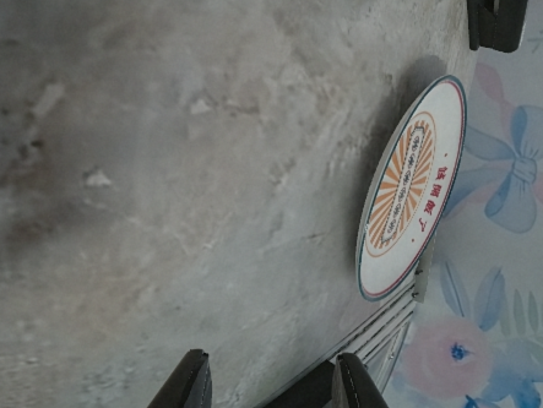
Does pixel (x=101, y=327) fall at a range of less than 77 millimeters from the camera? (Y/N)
N.
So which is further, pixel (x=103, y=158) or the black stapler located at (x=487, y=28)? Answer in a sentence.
The black stapler located at (x=487, y=28) sits farther back.
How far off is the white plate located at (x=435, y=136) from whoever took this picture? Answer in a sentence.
The white plate located at (x=435, y=136) sits about 320 millimeters away.
